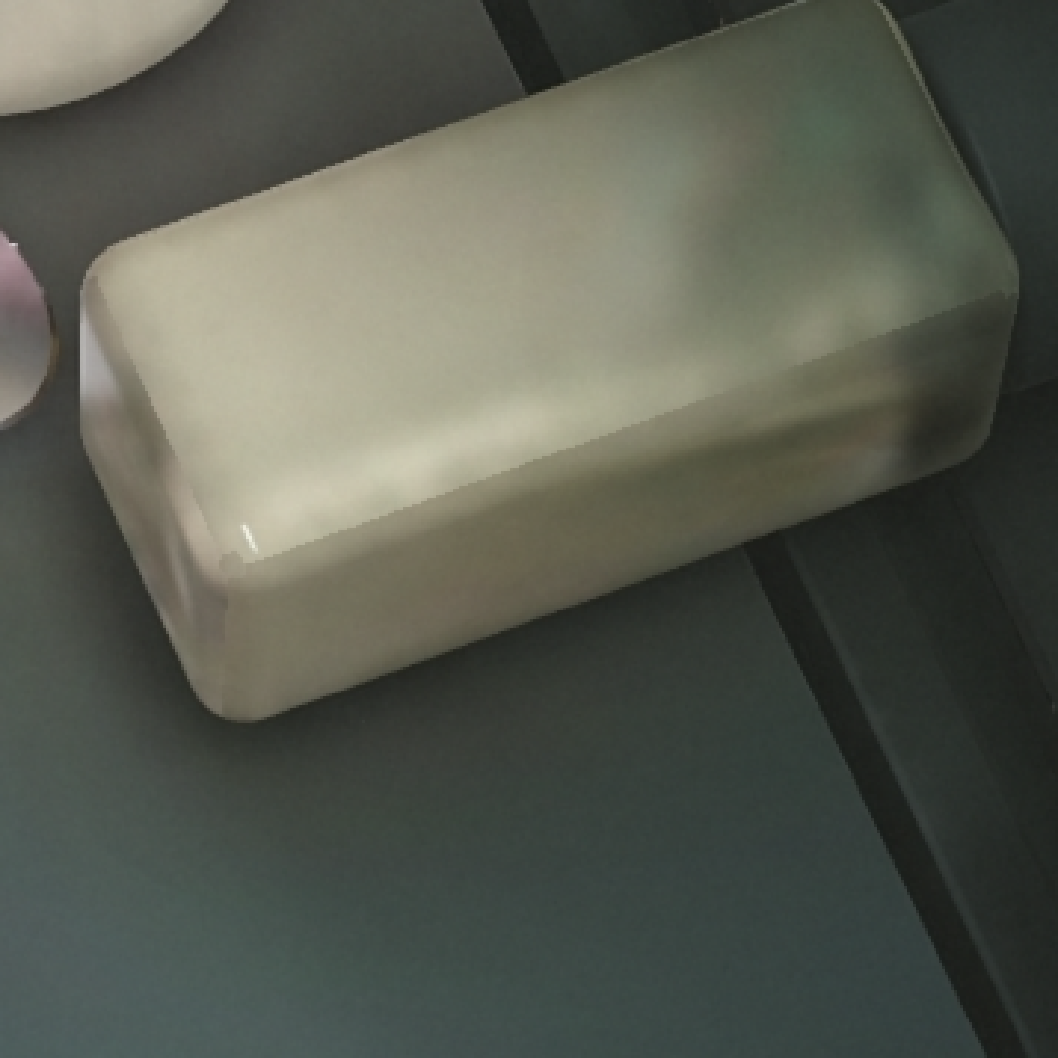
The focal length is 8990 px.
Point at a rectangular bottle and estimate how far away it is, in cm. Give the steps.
Position in the image: (700, 315)
Opposite edges: (112, 509), (980, 191)
Apparent size = √((980 − 112)² + (509 − 191)²) = 924 px
Actual size ≈ 9.3 cm
Distance = focal length × actual size / apparent size = 8990 × 9.3 / 924 = 90.5 cm
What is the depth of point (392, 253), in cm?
89.7
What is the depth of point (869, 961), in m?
0.907
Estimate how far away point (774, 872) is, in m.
0.911
